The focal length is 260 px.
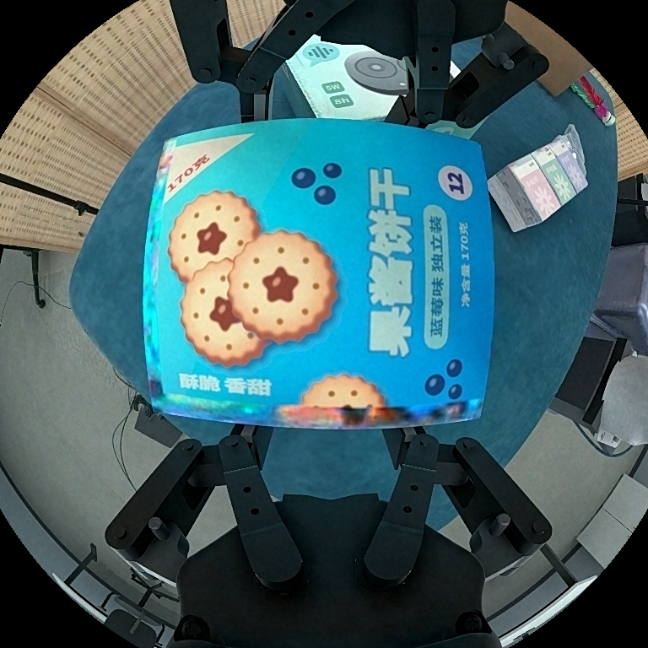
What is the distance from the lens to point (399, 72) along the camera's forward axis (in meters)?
0.140

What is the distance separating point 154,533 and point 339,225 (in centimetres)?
12.6

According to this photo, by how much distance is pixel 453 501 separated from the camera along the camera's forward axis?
8.0cm

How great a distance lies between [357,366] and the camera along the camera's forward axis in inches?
3.92

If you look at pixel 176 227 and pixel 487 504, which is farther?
pixel 176 227

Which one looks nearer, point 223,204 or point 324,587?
point 324,587

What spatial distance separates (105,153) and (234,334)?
3.669ft

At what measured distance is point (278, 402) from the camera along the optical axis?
0.101 meters

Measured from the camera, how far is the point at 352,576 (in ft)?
0.136

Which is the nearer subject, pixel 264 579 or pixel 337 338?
pixel 264 579

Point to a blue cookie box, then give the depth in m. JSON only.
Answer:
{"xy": [262, 267], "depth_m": 0.096}

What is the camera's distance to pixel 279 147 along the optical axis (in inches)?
3.60

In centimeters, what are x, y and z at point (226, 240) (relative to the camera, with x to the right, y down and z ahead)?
(-3.9, -3.4, 9.5)

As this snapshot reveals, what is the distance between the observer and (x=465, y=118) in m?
0.078

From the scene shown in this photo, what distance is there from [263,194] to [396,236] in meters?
0.056

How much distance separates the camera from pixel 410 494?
0.062 m

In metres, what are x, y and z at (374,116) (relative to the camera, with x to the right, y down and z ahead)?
(0.038, -0.155, 0.146)

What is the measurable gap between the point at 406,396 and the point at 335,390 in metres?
0.030
